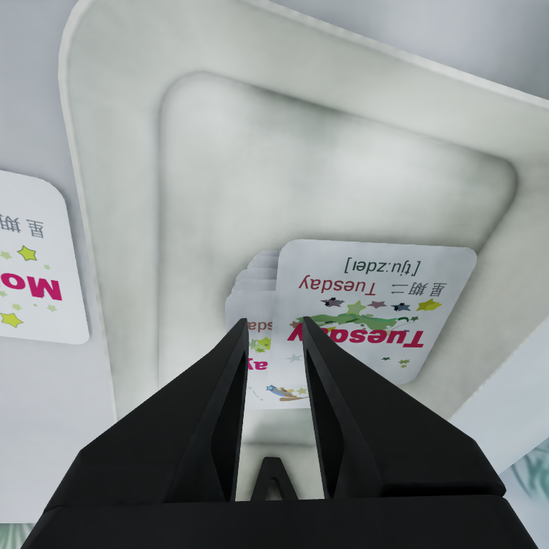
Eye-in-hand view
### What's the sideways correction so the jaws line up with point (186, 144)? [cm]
left by 3.6 centimeters

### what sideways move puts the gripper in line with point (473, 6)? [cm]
right by 7.1 centimeters

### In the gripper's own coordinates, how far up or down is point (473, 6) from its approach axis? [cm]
up by 12.0 centimeters

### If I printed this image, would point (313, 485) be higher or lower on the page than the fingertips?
lower

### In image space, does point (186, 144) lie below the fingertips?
no

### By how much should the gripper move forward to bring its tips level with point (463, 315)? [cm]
1.8 centimeters

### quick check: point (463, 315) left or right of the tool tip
right

